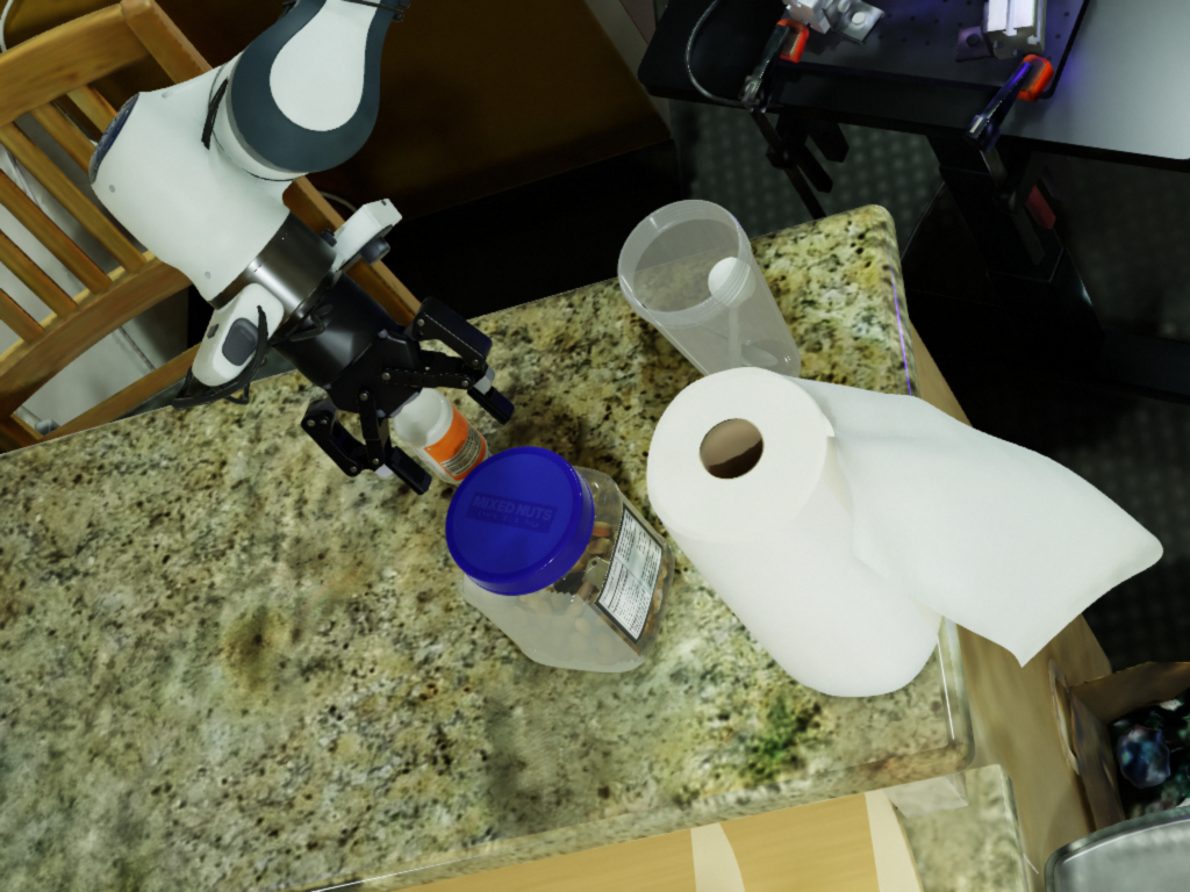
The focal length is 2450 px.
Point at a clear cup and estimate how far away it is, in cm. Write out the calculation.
Position in the image: (683, 252)
Opposite edges: (654, 326), (763, 277)
Span in pixels = √((763 - 654)² + (326 - 277)²) = 120 px
Actual span ≈ 9.6 cm
Distance = focal length × actual span / span in pixels = 2450 × 9.6 / 120 = 196.0 cm
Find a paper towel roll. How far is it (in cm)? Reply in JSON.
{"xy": [812, 548], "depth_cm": 163.7}
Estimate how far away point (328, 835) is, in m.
1.965
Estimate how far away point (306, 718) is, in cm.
202.4
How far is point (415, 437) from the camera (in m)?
1.975
